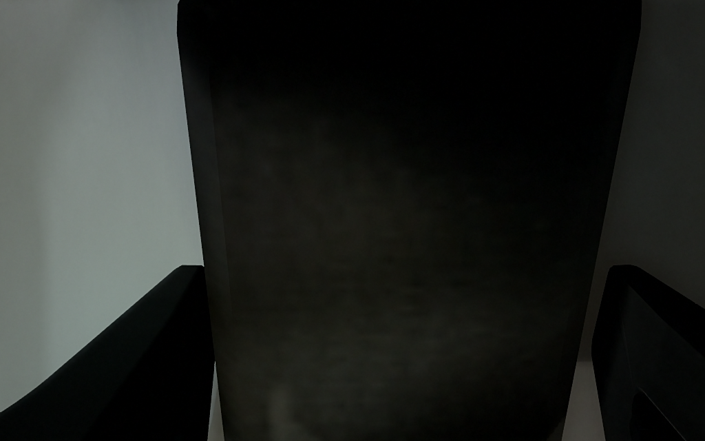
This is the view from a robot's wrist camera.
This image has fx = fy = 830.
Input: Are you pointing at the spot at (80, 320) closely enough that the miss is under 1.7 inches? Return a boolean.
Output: False
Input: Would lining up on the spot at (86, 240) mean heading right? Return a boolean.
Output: False
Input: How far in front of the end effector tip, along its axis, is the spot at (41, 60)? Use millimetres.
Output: 111 millimetres
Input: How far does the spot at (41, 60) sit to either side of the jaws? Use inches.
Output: Left 3.2 inches
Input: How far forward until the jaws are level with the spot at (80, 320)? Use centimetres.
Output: 6.5 centimetres
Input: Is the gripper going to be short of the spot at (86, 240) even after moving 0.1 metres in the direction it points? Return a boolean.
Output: False
